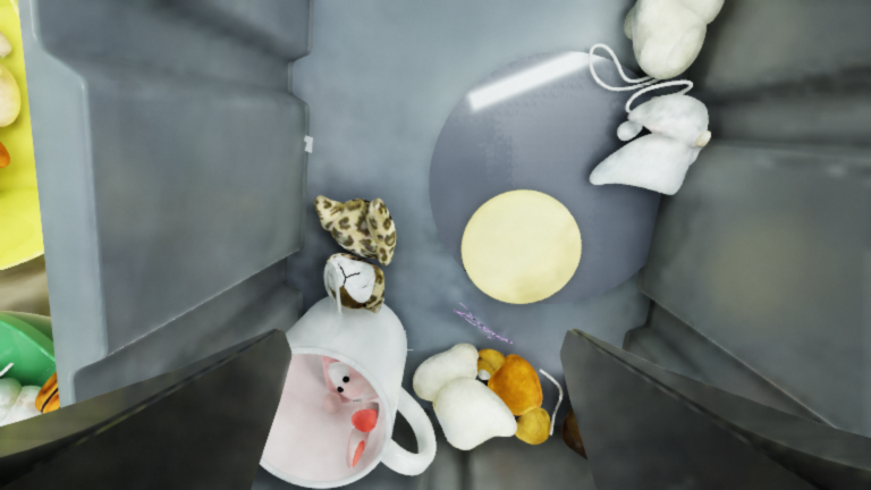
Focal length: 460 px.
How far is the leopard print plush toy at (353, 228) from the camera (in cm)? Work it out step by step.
Real size ≈ 3.1 cm
Endpoints: (352, 252), (355, 199)
Size in the image = √((355 − 352)² + (252 − 199)²) = 53 px
Distance from the camera = focal length × real size / size in the image = 460 × 3.1 / 53 = 26.9 cm
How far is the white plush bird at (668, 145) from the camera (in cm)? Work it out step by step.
Real size ≈ 4.2 cm
Endpoints: (622, 122), (695, 159)
Size in the image = √((695 − 622)² + (159 − 122)²) = 82 px
Distance from the camera = focal length × real size / size in the image = 460 × 4.2 / 82 = 23.6 cm
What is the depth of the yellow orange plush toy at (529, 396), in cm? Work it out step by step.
Real size ≈ 5.3 cm
Endpoints: (505, 357), (552, 433)
Size in the image = √((552 − 505)² + (433 − 357)²) = 89 px
Distance from the camera = focal length × real size / size in the image = 460 × 5.3 / 89 = 27.4 cm
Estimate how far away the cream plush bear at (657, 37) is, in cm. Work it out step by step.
Real size ≈ 4.3 cm
Endpoints: (629, 10), (688, 67)
Size in the image = √((688 − 629)² + (67 − 10)²) = 82 px
Distance from the camera = focal length × real size / size in the image = 460 × 4.3 / 82 = 24.1 cm
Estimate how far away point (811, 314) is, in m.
0.161
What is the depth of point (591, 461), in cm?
10.3
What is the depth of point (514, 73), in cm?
26.0
